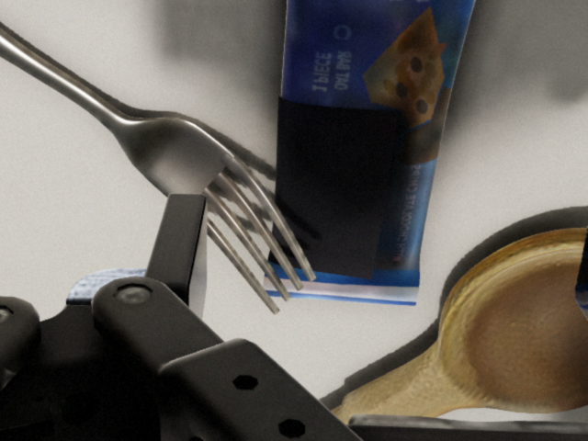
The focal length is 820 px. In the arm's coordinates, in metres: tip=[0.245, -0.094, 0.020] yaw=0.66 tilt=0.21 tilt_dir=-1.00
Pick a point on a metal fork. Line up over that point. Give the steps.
Metal fork: pixel (154, 146)
Spot straight below the gripper: (371, 92)
Offset right in the image ≈ -0.059 m
Offset up in the image ≈ -0.025 m
Image right, in the arm's axes = (cos(yaw), sin(yaw)) = (cos(0.66), sin(0.66)) = (0.790, 0.613)
Image up, in the arm's axes = (-sin(yaw), cos(yaw)) = (-0.613, 0.790)
Move = offset right × image right + offset up × image up = -0.059 × (0.790, 0.613) + (-0.025) × (-0.613, 0.790) = (-0.031, -0.056) m
Goal = tip + move = (0.245, -0.094) + (-0.031, -0.056) = (0.214, -0.150) m
Length of the move = √((-0.031)² + (-0.056)²) = 0.064 m
Already lined up (within 0.02 m)? 0.064 ≥ 0.02, so no
